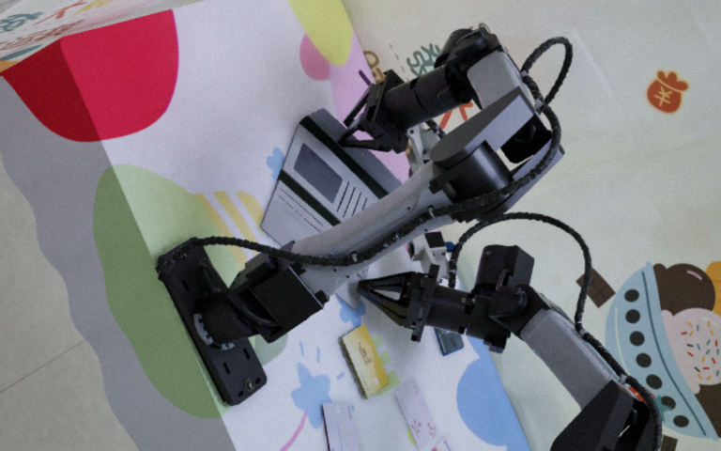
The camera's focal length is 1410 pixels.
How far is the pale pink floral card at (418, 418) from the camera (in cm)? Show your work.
Physical size ≈ 8.6 cm
Edges: (404, 385), (429, 442)
Size in the image = √((429 - 404)² + (442 - 385)²) = 62 px
Depth = focal length × physical size / size in the image = 1410 × 8.6 / 62 = 195.6 cm
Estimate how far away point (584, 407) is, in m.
1.66
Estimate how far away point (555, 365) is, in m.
1.73
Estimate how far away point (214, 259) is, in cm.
172.7
